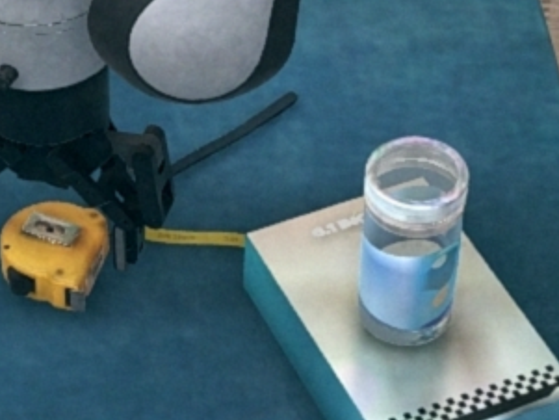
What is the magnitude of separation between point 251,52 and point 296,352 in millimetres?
275

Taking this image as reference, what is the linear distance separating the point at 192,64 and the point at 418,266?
8.37 inches

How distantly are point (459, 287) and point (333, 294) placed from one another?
74mm

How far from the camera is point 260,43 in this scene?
104.7 centimetres

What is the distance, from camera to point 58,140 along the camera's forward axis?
120.8cm

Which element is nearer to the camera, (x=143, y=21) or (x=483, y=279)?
(x=143, y=21)

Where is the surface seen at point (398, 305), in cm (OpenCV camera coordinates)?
(6.6, 5.3, 121.3)

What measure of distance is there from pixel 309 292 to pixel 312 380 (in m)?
0.050

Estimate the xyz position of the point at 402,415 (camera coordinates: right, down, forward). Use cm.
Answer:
(6.7, 11.2, 120.2)

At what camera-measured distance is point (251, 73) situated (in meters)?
1.058

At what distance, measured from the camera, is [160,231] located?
1.356m

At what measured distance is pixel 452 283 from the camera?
1219mm

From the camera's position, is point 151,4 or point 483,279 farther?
point 483,279

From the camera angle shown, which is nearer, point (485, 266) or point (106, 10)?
point (106, 10)

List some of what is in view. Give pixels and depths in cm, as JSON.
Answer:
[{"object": "yellow tape measure", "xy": [34, 266], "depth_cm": 129.6}, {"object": "clear plastic jar", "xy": [392, 288], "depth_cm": 120.5}]

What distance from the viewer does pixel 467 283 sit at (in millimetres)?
1272

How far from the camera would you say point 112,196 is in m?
1.258

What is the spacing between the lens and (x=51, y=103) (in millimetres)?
1187
